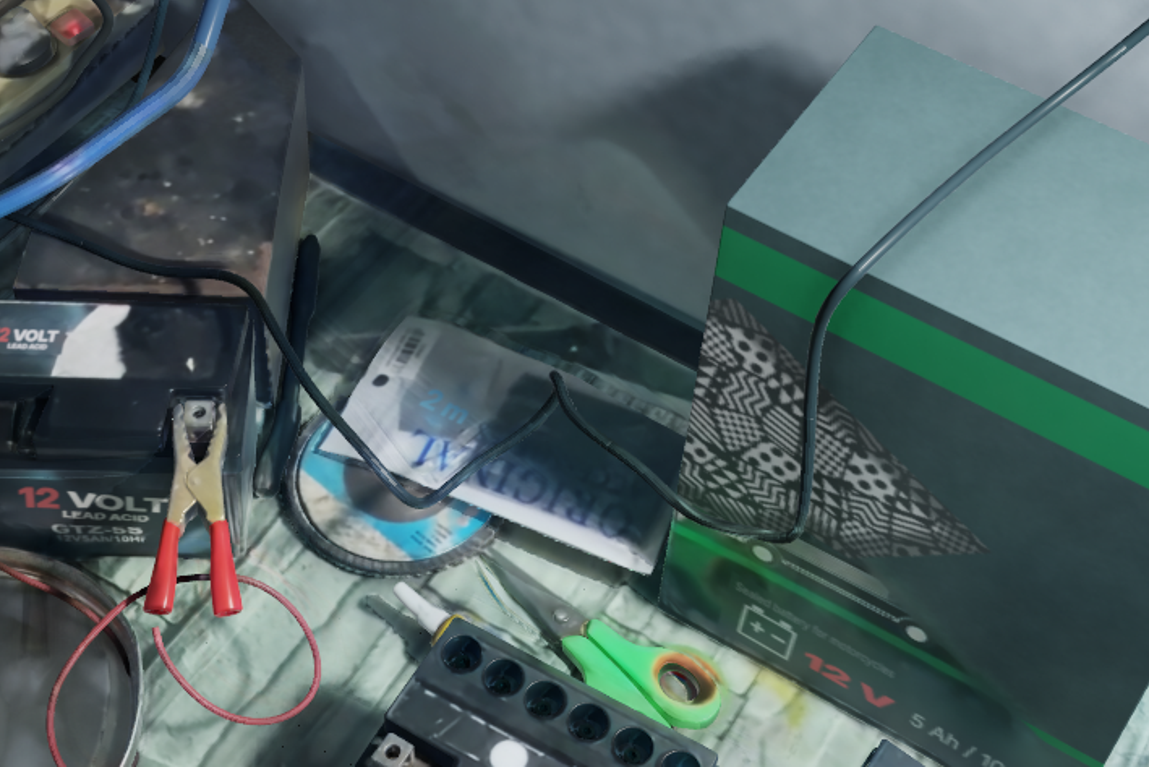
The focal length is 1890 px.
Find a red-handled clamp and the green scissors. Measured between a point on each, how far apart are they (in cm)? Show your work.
Red-handled clamp: pixel (185, 505), depth ~ 72.9 cm
Green scissors: pixel (616, 677), depth ~ 77.7 cm
Offset in the image plane ~ 18.3 cm
Depth offset = 77.7 - 72.9 = 4.8 cm
Total distance = sqrt(offset in the image plane**2 + depth offset**2) = sqrt(18.3**2 + 4.8**2) = 18.9 cm
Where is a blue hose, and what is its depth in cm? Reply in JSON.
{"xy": [81, 154], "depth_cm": 81.3}
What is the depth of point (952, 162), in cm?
64.9
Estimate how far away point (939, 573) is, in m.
0.692
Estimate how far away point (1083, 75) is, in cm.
66.0
